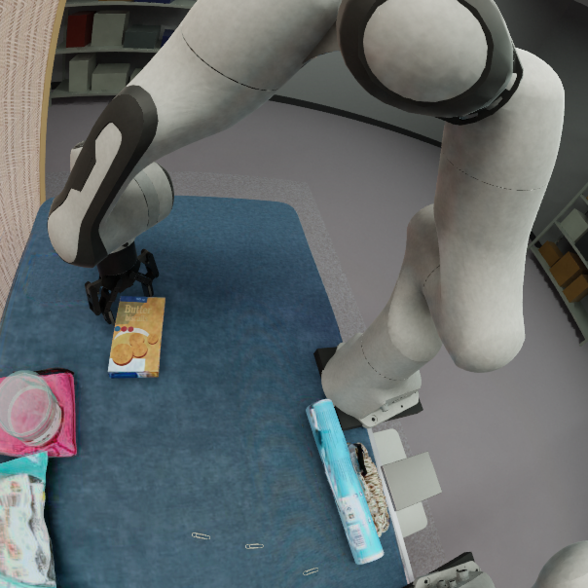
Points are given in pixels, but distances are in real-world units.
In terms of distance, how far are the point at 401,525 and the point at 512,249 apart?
3.808 feet

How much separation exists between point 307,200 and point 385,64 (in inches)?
90.14

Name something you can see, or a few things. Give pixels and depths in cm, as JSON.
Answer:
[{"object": "blue cylinder", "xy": [334, 471], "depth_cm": 52.5}, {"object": "clear plastic jar", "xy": [44, 438], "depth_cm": 41.0}]

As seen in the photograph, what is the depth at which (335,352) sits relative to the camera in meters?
0.700

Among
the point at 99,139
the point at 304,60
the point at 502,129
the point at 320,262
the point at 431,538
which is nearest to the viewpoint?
the point at 502,129

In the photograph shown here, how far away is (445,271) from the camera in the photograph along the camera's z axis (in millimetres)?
350

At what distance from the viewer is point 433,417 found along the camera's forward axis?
62.89 inches

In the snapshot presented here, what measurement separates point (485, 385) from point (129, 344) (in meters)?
1.986

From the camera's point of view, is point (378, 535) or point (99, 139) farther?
point (378, 535)

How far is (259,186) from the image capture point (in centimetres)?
231.5

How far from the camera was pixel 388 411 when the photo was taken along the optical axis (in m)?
0.647

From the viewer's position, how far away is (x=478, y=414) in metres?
1.695

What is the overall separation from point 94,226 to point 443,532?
5.551 feet

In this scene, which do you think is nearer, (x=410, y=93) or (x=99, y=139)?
(x=410, y=93)

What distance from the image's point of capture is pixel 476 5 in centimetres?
11.7

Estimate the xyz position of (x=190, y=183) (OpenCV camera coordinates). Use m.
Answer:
(-0.669, -0.717, 2.123)

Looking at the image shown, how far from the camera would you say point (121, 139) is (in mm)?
253

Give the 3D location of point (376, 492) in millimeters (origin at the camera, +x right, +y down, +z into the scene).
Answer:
(139, 339, 522)
